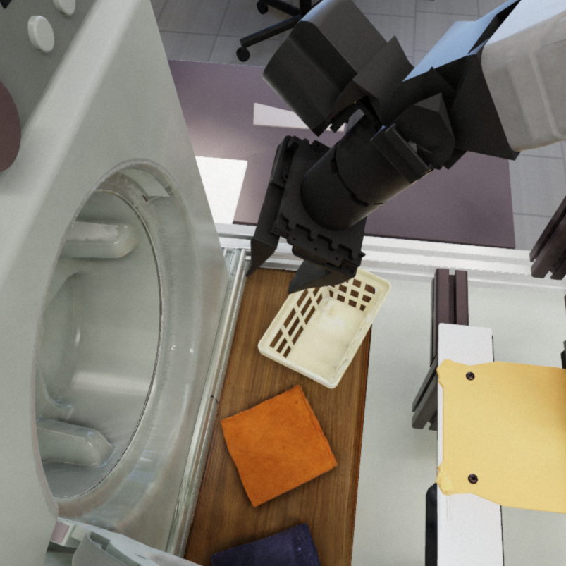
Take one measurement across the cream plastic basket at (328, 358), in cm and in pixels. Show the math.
True size ≈ 10.1 cm
Opposite edges: (288, 297), (362, 339)
Size in pixels = sqrt((362 - 288)^2 + (339 - 297)^2) = 85 px
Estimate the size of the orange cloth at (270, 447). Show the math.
True size ≈ 10.2 cm
Opposite edges: (235, 464), (319, 425)
Size in pixels = sqrt((319 - 235)^2 + (464 - 425)^2) = 93 px
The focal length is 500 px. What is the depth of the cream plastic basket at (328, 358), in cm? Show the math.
Distance from the camera = focal length * true size / size in pixels = 500 * 10.1 / 85 = 59.4 cm
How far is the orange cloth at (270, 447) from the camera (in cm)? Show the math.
Distance from the camera = focal length * true size / size in pixels = 500 * 10.2 / 93 = 54.8 cm
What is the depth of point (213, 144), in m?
0.963
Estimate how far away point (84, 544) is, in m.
0.253
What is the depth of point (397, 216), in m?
0.883
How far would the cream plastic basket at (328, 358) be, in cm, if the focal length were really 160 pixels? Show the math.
Distance from the camera = focal length * true size / size in pixels = 160 * 10.1 / 85 = 19.0 cm
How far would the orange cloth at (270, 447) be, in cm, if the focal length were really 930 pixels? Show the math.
Distance from the camera = focal length * true size / size in pixels = 930 * 10.2 / 93 = 102.0 cm
